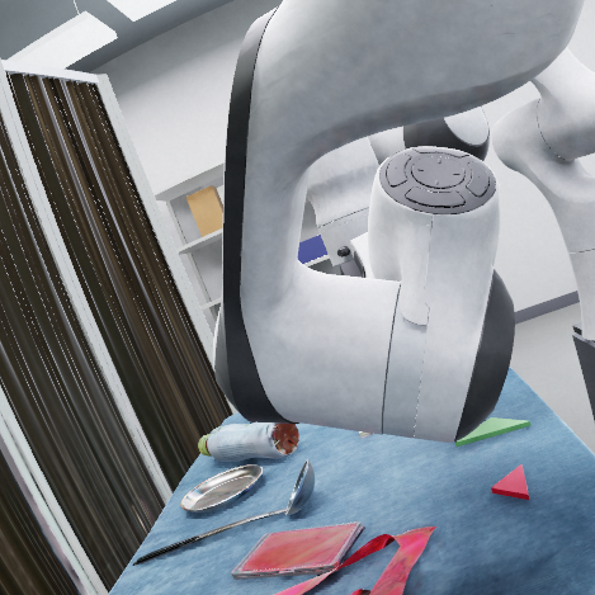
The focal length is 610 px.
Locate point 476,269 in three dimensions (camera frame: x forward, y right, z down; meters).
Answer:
(0.336, 0.101, -0.018)

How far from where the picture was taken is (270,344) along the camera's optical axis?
1.113 feet

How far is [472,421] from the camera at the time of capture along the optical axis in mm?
333

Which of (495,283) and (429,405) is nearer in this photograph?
(429,405)

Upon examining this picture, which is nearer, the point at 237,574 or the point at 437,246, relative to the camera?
the point at 437,246

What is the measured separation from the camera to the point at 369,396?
0.334m

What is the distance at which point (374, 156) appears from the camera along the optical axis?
654mm

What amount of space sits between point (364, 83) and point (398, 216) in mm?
132

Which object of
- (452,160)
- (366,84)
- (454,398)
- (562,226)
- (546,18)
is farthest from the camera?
(562,226)

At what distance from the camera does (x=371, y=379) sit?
331mm

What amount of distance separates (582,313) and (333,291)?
2.276 ft

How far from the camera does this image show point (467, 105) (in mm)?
222

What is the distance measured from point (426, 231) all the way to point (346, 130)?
110 mm

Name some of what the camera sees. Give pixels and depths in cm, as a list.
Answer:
- badge holder [273, 549]: 59.7 cm
- bottle [279, 445]: 90.2 cm
- metal plate [217, 492]: 87.9 cm
- ladle [300, 499]: 66.6 cm

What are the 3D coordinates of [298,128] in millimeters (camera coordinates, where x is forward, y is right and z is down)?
(246, 0, -70)

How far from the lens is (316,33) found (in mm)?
214

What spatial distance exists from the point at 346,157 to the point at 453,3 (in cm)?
44.7

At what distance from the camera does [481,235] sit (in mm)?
336
